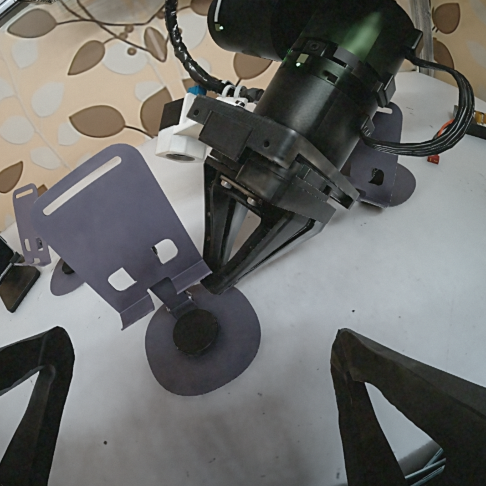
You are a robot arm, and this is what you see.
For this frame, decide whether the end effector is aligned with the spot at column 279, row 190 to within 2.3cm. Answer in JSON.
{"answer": false}

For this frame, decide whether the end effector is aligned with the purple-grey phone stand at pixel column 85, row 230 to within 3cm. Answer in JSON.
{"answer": false}

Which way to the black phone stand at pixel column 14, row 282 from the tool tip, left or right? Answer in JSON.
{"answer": "left"}

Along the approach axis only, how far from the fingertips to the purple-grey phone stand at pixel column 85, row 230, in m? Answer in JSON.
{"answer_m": 0.04}

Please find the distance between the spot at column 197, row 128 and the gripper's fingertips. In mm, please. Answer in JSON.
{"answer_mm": 140}

